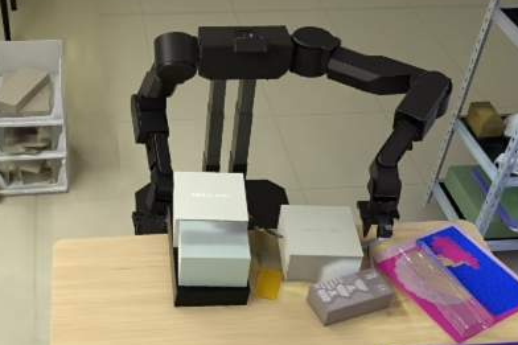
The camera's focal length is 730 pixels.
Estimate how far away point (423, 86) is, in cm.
192.7
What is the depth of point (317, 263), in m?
1.875
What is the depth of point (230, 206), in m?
1.900
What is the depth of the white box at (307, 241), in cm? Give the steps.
True span ≈ 20.7 cm
Edge pixels: (280, 249), (356, 228)
Apparent span = √((356 − 280)² + (249 − 228)²) = 79 px
Depth = focal length × true span ÷ apparent span = 730 × 20.7 ÷ 79 = 191.3 cm
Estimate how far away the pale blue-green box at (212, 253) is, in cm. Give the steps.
True span ≈ 17.3 cm
Edge pixels: (178, 253), (249, 253)
Apparent span = 249 − 178 = 71 px
Depth = focal length × true span ÷ apparent span = 730 × 17.3 ÷ 71 = 177.9 cm
